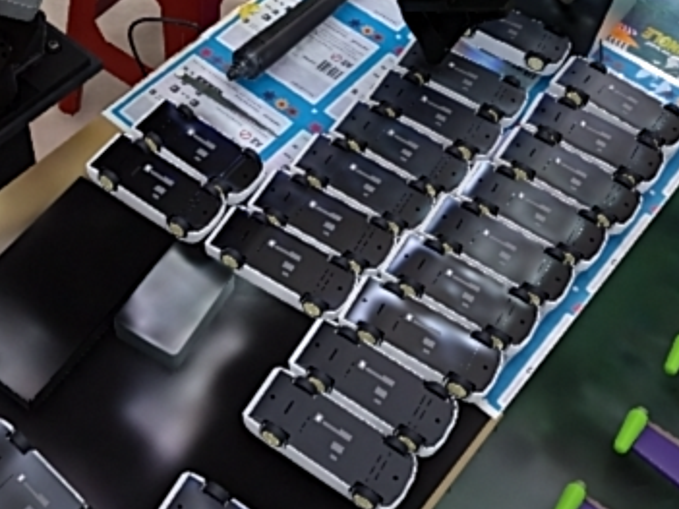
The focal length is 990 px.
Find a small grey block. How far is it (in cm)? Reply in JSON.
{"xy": [175, 314], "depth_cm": 80.8}
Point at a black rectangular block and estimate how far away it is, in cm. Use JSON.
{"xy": [72, 273], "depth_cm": 83.8}
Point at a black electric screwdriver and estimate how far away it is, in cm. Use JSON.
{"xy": [258, 57], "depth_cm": 98.6}
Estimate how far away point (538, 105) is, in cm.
95.0
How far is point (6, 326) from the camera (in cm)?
80.6
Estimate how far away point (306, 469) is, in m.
0.740
